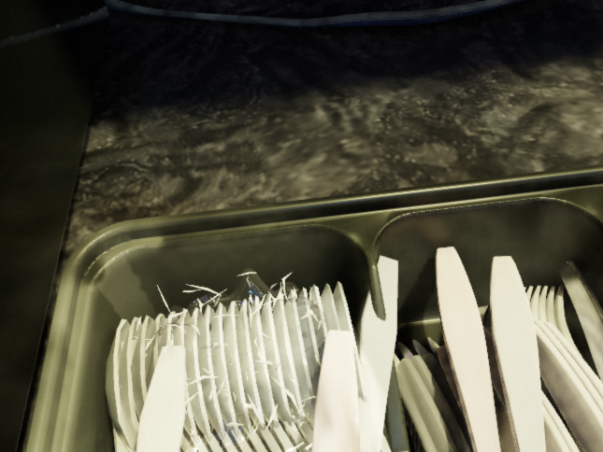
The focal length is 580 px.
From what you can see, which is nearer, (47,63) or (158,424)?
(158,424)

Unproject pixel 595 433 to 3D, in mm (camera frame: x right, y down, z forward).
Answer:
(95, 67, 189)

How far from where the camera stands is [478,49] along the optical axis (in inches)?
16.50

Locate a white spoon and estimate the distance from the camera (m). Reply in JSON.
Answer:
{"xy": [165, 391], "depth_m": 0.179}

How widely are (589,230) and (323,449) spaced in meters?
0.14

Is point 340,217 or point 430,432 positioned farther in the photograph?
point 340,217

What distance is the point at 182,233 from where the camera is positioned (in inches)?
8.92

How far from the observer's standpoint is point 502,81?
15.45 inches

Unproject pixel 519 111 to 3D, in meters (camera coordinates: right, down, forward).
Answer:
(0.139, -0.073, 0.371)

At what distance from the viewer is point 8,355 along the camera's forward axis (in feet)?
0.73

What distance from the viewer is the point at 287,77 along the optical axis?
408 millimetres

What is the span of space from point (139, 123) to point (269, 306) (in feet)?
0.72

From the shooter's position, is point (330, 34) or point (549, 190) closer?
point (549, 190)

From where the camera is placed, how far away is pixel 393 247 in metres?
0.24

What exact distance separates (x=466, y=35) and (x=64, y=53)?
283mm

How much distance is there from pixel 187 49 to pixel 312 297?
0.29 m

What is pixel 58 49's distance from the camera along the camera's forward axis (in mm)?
318

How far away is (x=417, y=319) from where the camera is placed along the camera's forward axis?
0.27 meters
